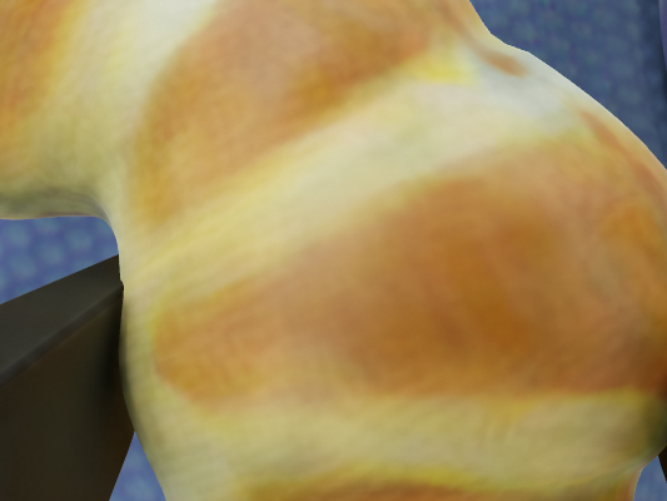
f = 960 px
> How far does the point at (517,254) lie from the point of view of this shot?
86 mm.
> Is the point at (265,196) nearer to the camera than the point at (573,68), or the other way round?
The point at (265,196).
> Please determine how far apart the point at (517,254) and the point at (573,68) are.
103 mm.
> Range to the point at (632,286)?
90 mm.
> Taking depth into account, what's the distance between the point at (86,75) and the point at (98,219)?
73 mm.
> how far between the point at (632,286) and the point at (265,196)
35 mm.
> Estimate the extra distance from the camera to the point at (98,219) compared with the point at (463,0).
65 mm.
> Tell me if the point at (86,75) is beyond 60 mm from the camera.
Yep.
